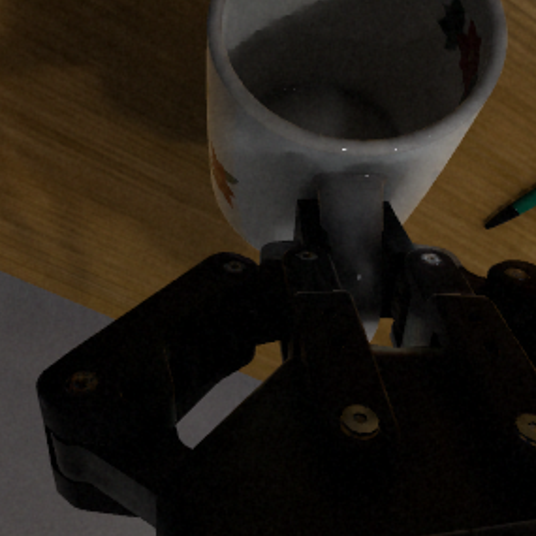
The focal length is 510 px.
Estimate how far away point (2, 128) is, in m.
0.337
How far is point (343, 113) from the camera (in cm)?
25.2
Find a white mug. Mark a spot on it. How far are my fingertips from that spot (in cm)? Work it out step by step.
Where the fingertips would meet: at (338, 224), depth ≈ 17.1 cm
White mug: at (303, 27), depth ≈ 21.5 cm
Ahead = object depth - fingertip depth = 21.5 - 17.1 = 4.4 cm
Right of the fingertips ≈ -0.5 cm
Down from the fingertips ≈ -8.4 cm
Distance = sqrt(ahead^2 + right^2 + down^2) = sqrt(4.4^2 + (-0.5)^2 + (-8.4)^2) = 9.5 cm
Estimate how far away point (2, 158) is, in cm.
35.2
